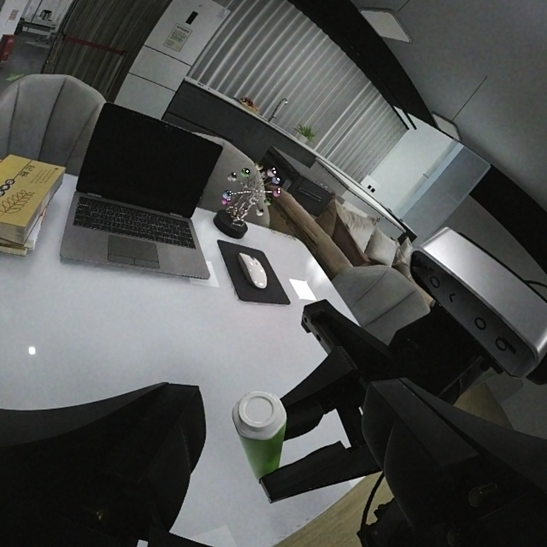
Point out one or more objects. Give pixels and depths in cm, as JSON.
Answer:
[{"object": "green marker pen", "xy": [261, 454], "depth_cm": 7.1}, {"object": "white computer mouse", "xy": [257, 273], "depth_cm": 62.5}]

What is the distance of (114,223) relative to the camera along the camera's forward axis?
18.21 inches

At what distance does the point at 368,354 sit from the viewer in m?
0.14

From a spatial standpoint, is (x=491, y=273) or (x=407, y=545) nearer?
(x=491, y=273)

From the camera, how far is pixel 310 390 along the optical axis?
12.3cm

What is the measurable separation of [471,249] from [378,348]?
71mm

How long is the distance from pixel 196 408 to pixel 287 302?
59.6cm

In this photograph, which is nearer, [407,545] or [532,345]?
[532,345]

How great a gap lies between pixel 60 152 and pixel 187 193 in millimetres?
494

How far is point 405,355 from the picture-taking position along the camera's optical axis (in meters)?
0.12

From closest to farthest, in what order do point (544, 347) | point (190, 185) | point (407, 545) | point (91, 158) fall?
point (544, 347) < point (407, 545) < point (91, 158) < point (190, 185)

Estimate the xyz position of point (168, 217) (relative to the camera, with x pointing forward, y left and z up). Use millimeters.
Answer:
(592, 244, 130)

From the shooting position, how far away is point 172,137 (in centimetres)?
50.3

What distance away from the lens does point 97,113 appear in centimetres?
60.0

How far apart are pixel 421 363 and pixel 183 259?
48.8 cm

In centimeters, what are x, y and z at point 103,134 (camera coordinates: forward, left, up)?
(41.8, 33.9, 27.7)

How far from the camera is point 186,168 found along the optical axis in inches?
22.22

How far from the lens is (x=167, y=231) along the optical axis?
0.55 metres
